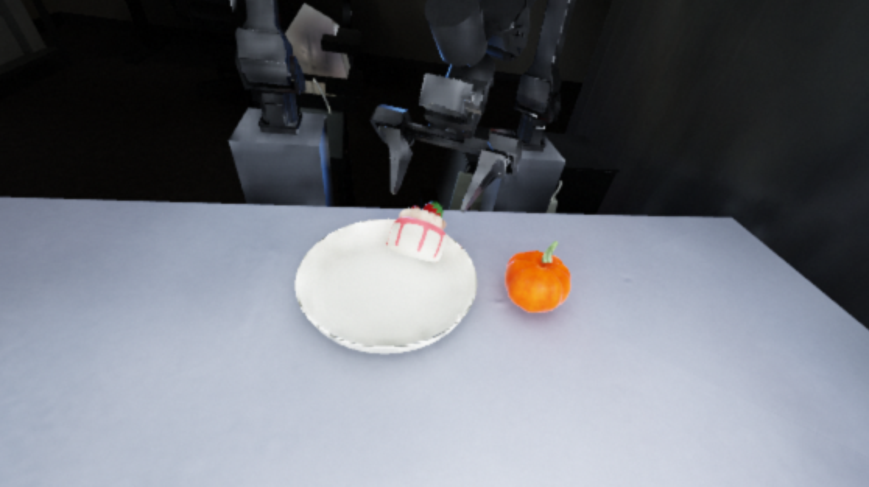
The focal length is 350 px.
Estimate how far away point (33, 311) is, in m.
0.321
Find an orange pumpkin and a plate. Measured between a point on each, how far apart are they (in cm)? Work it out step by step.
Orange pumpkin: pixel (530, 280), depth ~ 39.9 cm
Plate: pixel (382, 307), depth ~ 39.2 cm
Difference across the image ~ 16.7 cm
Depth difference = 39.9 - 39.2 = 0.7 cm
Distance = sqrt(difference across the image**2 + depth difference**2) = sqrt(16.7**2 + 0.7**2) = 16.7 cm
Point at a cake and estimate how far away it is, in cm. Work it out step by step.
Pixel: (415, 232)
Edge pixels: (412, 256), (427, 204)
Apparent size = sqrt((427 - 412)**2 + (256 - 204)**2) = 54 px
True size ~ 6.7 cm
Distance = focal length * true size / apparent size = 350 * 6.7 / 54 = 43.4 cm
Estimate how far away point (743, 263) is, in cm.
60.1
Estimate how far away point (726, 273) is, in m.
0.571
